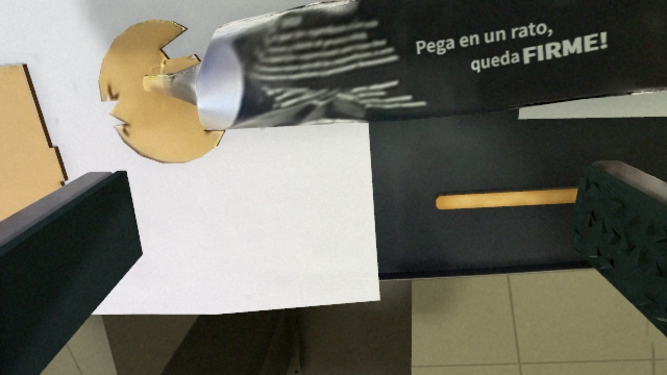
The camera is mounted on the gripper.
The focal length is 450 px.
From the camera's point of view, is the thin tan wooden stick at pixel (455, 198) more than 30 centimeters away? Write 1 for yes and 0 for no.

0

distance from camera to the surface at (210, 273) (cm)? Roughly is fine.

Depth: 20 centimeters.

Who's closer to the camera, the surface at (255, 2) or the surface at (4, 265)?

The surface at (4, 265).

